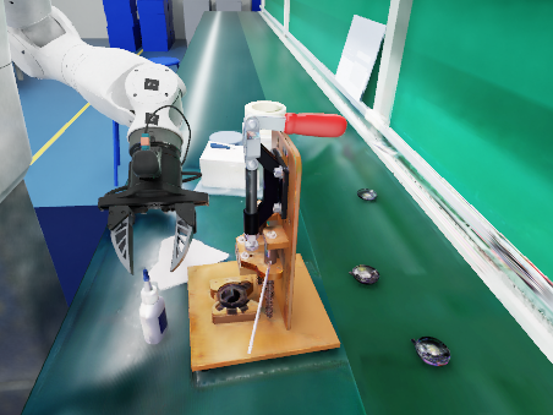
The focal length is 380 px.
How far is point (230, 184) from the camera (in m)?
0.853
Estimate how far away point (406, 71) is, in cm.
99.2
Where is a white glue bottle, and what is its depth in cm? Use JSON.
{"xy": [153, 321], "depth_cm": 47.7}
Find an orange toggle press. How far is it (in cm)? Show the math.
Location: (218, 333)
Opposite edges: (261, 359), (269, 115)
Size in pixels = sqrt((269 - 261)^2 + (359 - 115)^2) = 244 px
True size ≈ 29.2 cm
Distance from the camera = focal length * true size / size in pixels = 380 * 29.2 / 244 = 45.5 cm
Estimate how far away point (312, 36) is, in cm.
205.1
